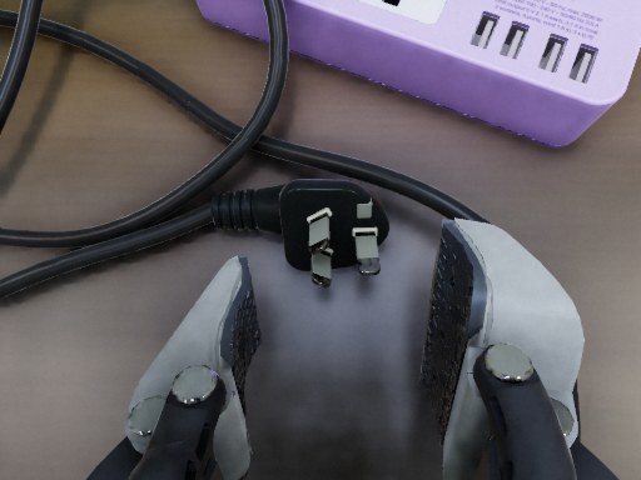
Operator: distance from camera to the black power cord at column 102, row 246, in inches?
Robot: I'd estimate 6.1 inches.
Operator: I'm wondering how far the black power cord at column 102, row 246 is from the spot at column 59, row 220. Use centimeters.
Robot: Roughly 3.1 centimeters in a straight line.
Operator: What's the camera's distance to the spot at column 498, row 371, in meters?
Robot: Close to 0.075 meters.
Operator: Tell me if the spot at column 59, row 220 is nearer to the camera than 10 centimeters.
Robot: no
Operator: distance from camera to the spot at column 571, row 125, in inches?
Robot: Somewhere near 6.0 inches.
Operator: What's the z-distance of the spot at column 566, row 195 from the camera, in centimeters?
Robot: Maybe 16.5 centimeters.
